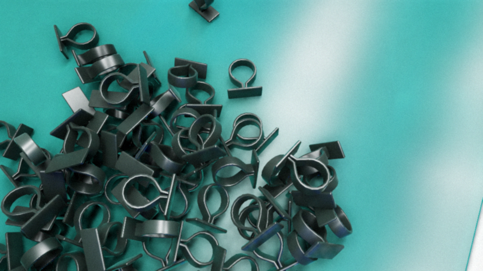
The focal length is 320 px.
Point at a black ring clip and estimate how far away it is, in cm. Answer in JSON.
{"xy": [69, 41], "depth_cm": 14.5}
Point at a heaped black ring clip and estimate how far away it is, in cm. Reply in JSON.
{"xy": [275, 204], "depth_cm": 11.0}
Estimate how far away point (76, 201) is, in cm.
11.9
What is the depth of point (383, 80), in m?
0.144
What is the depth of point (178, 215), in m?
0.122
